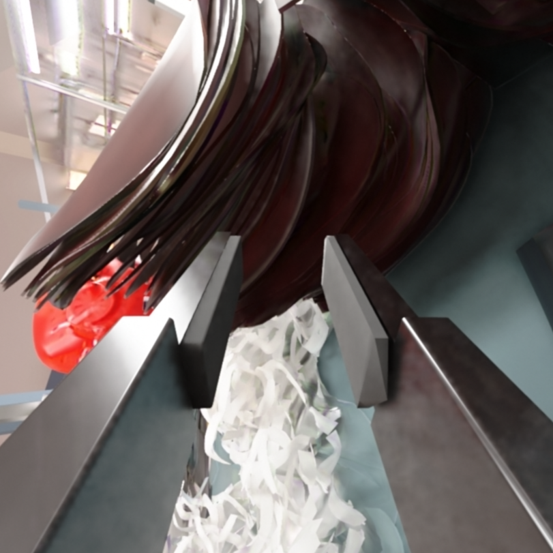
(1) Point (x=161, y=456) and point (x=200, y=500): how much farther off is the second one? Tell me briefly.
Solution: Something like 36.5cm.
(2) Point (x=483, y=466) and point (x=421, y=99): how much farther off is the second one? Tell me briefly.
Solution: Something like 12.7cm.
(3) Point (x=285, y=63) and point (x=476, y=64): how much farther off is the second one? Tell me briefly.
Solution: Something like 2.4cm.
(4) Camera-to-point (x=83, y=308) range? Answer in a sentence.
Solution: I'd estimate 94.5cm.
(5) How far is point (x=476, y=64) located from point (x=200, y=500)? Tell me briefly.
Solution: Somewhere around 58.0cm.
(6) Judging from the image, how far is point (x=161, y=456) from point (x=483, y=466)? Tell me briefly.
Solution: Best guess: 3.3cm.
